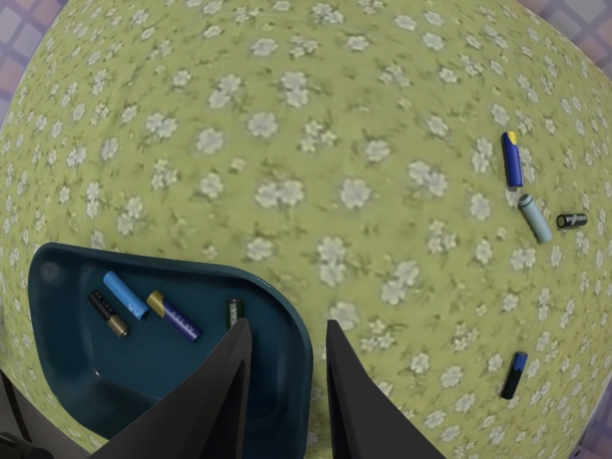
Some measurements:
From the lens, the black battery located at (512, 382) is about 16.8 cm away.
The direct distance between the sky blue battery located at (116, 283) and the black battery located at (512, 382) works out to 36.8 cm.
The point at (321, 75) and the point at (472, 374) sit about 29.2 cm from each other.
From the look of it, the point at (100, 335) is 18.8 cm from the camera.
Measured from the camera, the sky blue battery located at (116, 283) is 17.7 cm away.
The distance between the camera and the point at (472, 374) comes out to 18.2 cm.
The point at (190, 135) lies at roughly 19.2 cm from the camera.
